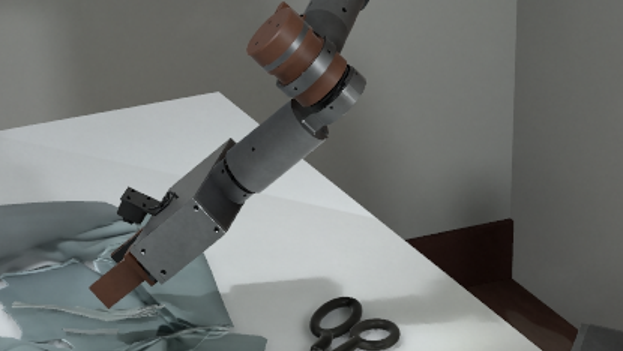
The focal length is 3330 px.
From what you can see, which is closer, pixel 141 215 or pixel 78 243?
pixel 141 215

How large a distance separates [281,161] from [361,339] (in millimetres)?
222

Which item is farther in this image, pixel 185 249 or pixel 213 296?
pixel 213 296

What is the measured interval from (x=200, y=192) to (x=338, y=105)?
0.149 metres

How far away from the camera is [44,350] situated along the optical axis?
307.4cm

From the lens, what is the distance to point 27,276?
323.9 centimetres

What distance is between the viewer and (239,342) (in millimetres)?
3108

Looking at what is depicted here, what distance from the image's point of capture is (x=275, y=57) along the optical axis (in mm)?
2911

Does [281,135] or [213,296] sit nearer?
[281,135]

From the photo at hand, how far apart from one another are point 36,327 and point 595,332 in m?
0.824

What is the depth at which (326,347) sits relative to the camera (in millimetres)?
3091

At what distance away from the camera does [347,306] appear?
10.437 feet

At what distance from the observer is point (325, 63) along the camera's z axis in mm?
2918

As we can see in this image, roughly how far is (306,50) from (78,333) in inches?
15.29

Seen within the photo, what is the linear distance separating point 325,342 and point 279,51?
1.060 ft

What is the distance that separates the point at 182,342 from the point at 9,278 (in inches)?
9.47

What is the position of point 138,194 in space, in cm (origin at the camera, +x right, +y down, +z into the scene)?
(-15.8, 1.7, 304.8)

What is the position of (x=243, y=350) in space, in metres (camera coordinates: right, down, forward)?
(-0.063, 0.163, 3.094)

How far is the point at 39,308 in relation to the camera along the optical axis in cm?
316.7

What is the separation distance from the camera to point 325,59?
291.9 centimetres

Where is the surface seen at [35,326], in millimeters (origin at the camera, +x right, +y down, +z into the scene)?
(-259, 142, 3130)
